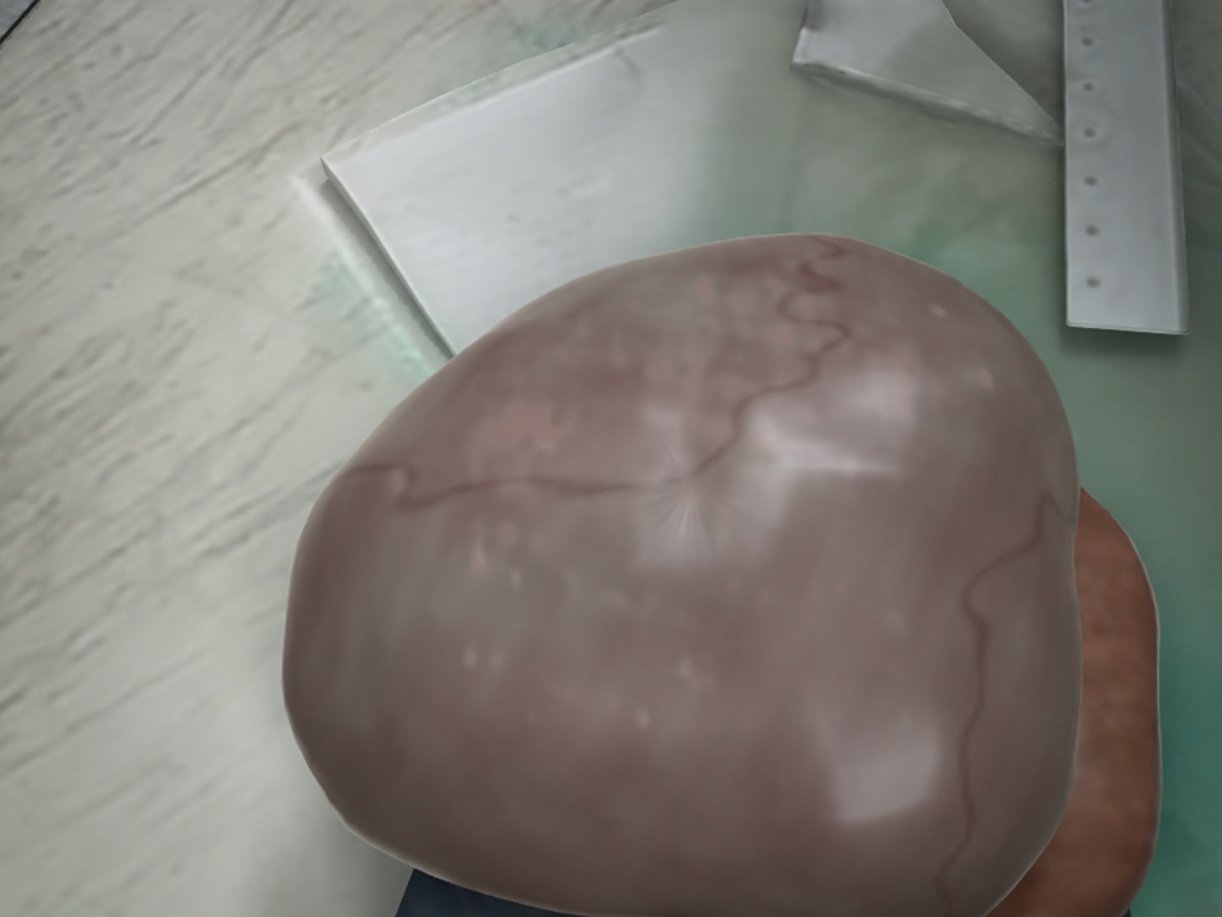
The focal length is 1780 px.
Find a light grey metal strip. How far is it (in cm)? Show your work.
Position in the image: (1107, 232)
Edges: (1064, 168), (1181, 166)
Span in the image = sqrt((1181 - 1064)^2 + (168 - 166)^2) = 117 px
Actual span ≈ 1.4 cm
Distance from the camera = focal length * actual span / span in the image = 1780 * 1.4 / 117 = 21.3 cm
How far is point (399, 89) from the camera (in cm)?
22.2
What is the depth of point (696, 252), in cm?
14.8
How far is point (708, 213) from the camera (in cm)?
20.8
